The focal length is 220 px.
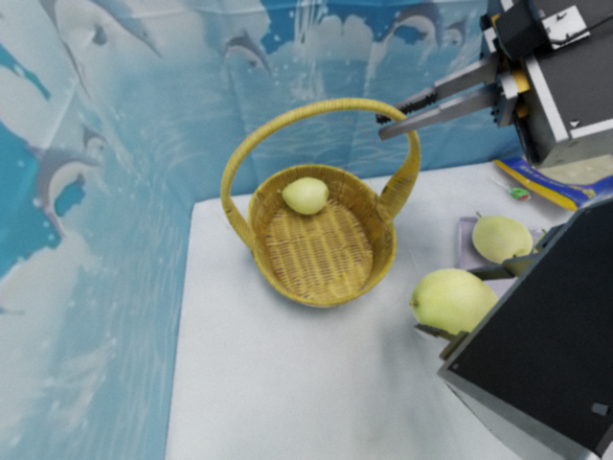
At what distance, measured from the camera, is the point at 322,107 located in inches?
7.53

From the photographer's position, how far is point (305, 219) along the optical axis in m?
0.459

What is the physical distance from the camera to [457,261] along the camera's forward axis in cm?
41.0

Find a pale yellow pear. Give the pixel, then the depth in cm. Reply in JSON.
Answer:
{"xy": [511, 238], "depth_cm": 34.9}

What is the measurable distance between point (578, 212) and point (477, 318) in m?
0.110

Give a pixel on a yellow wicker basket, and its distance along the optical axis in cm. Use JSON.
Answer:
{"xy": [348, 230], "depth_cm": 44.4}

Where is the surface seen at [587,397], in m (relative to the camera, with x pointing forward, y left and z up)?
(0.073, -0.092, -0.055)

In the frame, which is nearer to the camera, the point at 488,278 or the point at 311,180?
the point at 488,278

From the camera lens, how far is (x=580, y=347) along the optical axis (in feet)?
0.282

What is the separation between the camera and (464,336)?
5.74 inches

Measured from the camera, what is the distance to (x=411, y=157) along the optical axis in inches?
10.84

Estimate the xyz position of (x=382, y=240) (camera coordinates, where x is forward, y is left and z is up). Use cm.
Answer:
(38.5, -13.3, -1.8)

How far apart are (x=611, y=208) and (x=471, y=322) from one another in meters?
0.123

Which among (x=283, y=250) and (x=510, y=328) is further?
(x=283, y=250)

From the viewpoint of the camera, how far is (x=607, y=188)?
0.433 meters

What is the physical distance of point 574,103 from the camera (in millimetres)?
141

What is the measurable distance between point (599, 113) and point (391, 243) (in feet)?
0.777

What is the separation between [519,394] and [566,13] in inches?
9.46

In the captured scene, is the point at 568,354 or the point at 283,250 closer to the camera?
the point at 568,354
